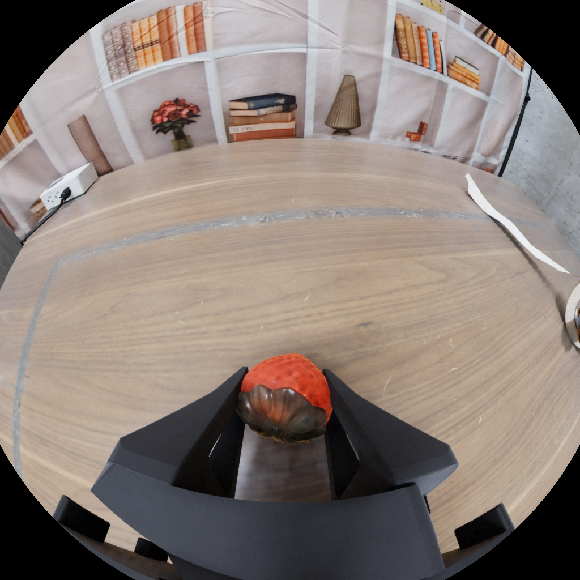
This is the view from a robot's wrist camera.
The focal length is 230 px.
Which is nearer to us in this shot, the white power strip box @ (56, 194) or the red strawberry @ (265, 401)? The red strawberry
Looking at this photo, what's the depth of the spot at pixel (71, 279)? Approx. 17.9 cm
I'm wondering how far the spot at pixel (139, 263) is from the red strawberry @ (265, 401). Approx. 19.7 cm
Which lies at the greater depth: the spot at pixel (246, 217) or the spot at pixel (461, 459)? The spot at pixel (246, 217)
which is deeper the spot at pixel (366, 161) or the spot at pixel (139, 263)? The spot at pixel (366, 161)
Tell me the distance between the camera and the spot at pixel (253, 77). Approx. 26.3 cm
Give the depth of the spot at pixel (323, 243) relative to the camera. Approx. 21.1 cm
